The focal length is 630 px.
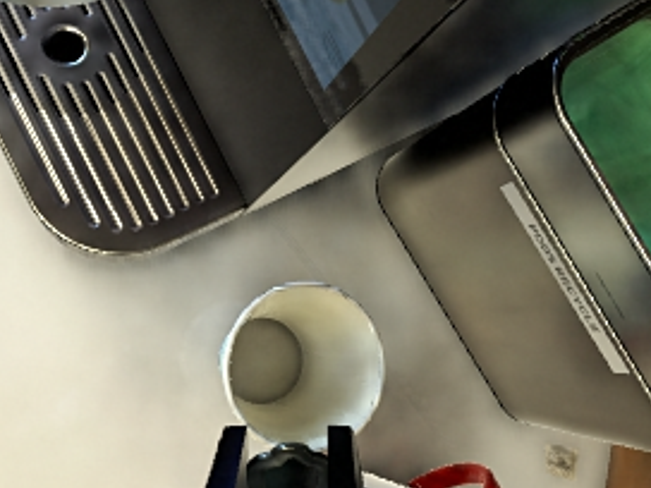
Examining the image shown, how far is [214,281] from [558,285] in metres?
0.225

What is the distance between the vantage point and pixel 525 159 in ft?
1.041

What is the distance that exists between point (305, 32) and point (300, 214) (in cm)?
23.9

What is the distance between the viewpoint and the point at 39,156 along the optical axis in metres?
0.374

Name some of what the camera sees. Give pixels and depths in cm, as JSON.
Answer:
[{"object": "drip tray", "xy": [53, 111], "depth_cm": 38.0}]

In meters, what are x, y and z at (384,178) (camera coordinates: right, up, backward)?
(0.044, 0.051, -0.472)

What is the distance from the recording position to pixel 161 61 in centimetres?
40.5

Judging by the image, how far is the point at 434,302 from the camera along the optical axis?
0.489 m

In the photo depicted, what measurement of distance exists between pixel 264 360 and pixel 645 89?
0.961ft

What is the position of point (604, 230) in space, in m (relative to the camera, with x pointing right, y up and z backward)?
(0.132, 0.007, -0.299)

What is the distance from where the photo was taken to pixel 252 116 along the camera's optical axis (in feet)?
1.074

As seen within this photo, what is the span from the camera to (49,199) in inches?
14.63

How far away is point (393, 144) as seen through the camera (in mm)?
496

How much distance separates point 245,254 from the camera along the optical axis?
448mm
